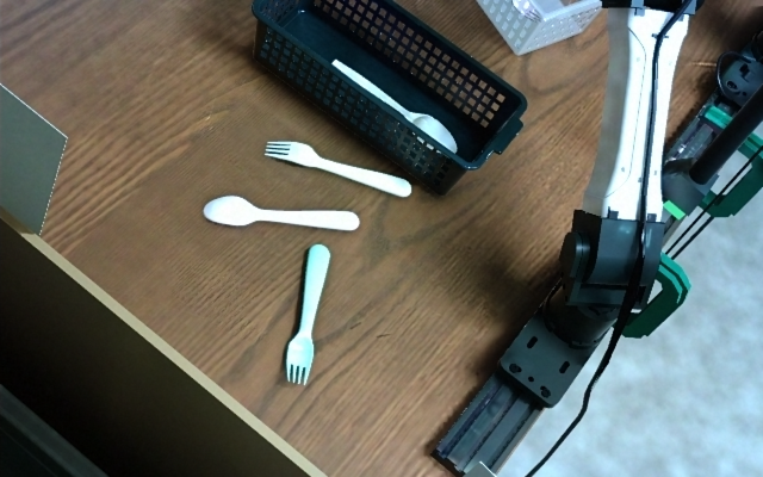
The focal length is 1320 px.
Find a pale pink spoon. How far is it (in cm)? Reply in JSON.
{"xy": [249, 214], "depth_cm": 133.5}
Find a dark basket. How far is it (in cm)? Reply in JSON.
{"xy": [314, 42], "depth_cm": 147.2}
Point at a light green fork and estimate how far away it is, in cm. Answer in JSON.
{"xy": [302, 346], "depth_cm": 128.3}
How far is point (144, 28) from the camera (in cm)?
142.4
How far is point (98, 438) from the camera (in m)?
0.71
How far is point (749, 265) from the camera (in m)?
2.46
